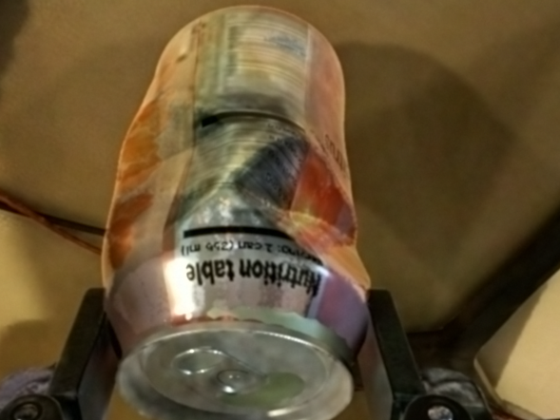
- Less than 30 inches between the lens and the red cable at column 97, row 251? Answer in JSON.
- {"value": true}
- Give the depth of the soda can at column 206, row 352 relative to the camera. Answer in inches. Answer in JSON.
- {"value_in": 5.0}
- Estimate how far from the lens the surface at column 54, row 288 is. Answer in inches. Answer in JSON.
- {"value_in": 14.8}
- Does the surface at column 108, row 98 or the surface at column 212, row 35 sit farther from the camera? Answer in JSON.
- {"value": "surface at column 108, row 98"}
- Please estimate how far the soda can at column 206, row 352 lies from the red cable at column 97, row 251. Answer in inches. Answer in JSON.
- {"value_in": 8.9}
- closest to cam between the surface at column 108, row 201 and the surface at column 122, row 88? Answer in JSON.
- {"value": "surface at column 122, row 88"}
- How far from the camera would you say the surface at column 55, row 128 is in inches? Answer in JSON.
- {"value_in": 11.0}
